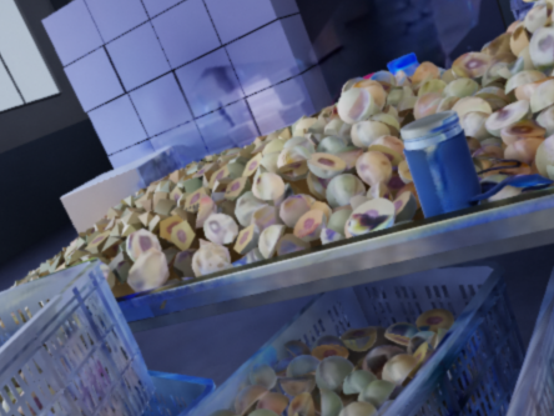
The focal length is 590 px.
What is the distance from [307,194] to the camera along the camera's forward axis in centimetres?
109.7

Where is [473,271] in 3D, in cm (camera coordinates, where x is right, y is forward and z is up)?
(34.0, 105.0, -11.2)

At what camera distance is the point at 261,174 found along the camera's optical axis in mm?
1063

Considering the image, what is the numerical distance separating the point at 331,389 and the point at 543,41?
68.7cm

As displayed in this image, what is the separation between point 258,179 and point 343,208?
160 millimetres

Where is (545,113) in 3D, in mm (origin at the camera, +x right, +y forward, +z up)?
(400, 925, 141)

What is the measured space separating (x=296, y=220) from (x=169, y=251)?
285mm

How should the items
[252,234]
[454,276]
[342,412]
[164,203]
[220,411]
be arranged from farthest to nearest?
[164,203] → [454,276] → [252,234] → [220,411] → [342,412]

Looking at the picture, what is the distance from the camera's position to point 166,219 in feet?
3.800

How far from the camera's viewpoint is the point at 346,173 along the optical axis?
107.7 centimetres

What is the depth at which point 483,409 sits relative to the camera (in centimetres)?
94.3

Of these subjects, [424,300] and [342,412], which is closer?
[342,412]

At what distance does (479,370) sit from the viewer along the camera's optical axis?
938 millimetres

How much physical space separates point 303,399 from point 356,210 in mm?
301

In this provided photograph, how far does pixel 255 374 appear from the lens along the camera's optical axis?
99.8 cm

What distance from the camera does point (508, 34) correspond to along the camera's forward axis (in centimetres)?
120.8

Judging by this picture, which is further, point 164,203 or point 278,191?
point 164,203

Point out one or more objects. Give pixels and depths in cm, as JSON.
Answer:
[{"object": "blue flask", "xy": [432, 156], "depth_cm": 81.9}]
